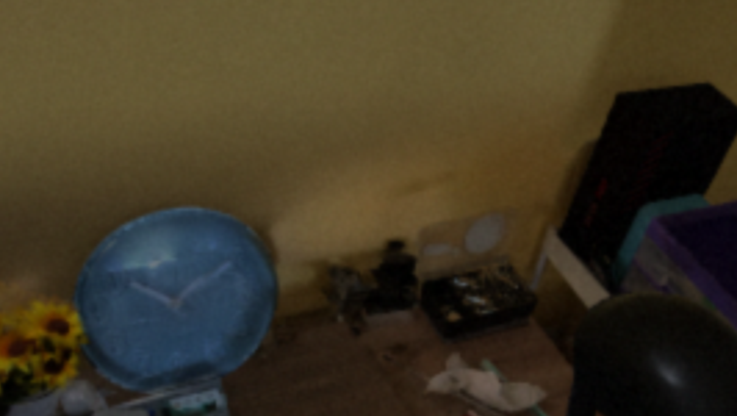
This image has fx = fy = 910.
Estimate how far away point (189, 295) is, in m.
1.123
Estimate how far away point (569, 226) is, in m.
1.399
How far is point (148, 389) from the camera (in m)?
1.107
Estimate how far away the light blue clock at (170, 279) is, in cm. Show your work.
Physical size ≈ 22.2 cm
Edges: (154, 214), (196, 382)
Size in pixels = sqrt((196 - 154)^2 + (382 - 214)^2) = 173 px
Depth = focal length * physical size / size in pixels = 910 * 22.2 / 173 = 116.8 cm
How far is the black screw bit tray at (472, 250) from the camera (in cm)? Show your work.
Physical size ≈ 17.4 cm
Edges: (458, 219), (485, 335)
Size in pixels = sqrt((485 - 458)^2 + (335 - 219)^2) = 119 px
Depth = focal length * physical size / size in pixels = 910 * 17.4 / 119 = 133.1 cm
